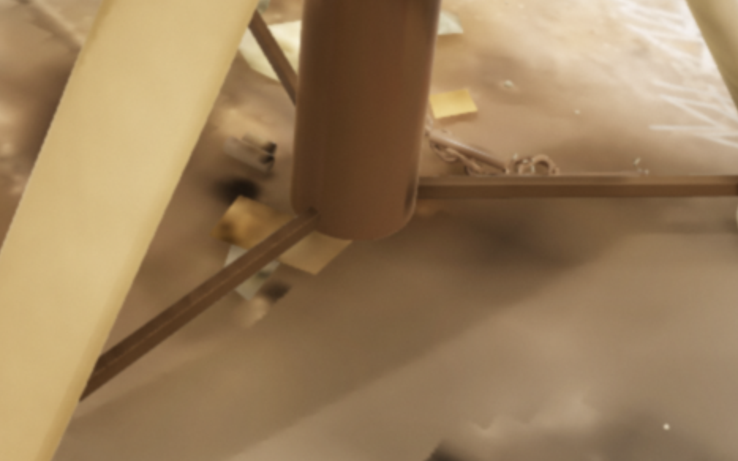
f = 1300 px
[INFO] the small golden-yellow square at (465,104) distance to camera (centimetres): 44.9
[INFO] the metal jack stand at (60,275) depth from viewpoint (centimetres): 28.1
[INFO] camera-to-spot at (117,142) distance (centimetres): 27.5
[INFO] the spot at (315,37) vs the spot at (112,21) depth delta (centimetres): 5.7
